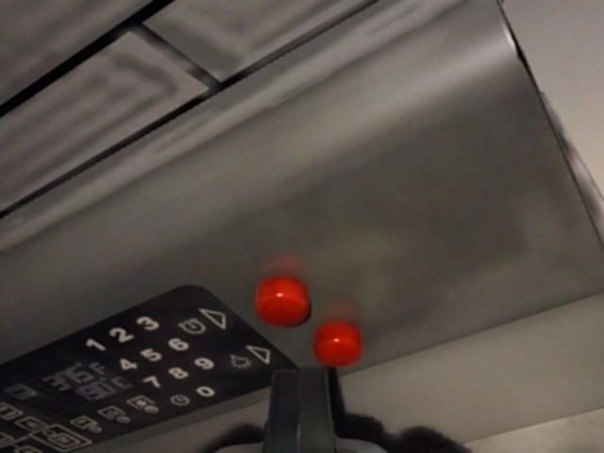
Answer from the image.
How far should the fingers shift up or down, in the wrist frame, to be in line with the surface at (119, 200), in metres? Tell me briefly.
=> 0.05m up.
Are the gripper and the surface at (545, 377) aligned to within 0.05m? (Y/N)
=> N
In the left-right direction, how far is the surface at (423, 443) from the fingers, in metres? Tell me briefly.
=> It's 0.04m to the right.
